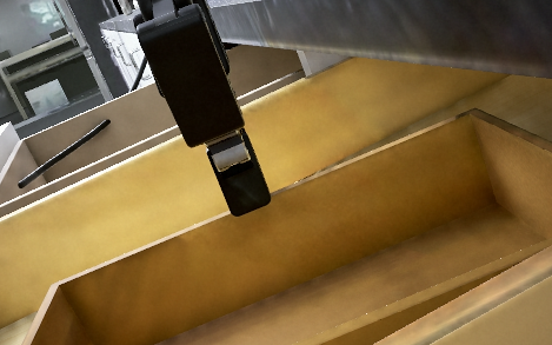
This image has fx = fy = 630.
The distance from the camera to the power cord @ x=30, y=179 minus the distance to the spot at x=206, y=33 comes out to 507 millimetres.
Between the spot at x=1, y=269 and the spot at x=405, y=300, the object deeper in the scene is the spot at x=1, y=269.
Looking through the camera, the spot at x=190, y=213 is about 517 millimetres away.
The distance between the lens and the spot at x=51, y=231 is 488 millimetres.
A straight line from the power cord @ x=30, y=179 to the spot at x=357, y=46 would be 534 millimetres long.
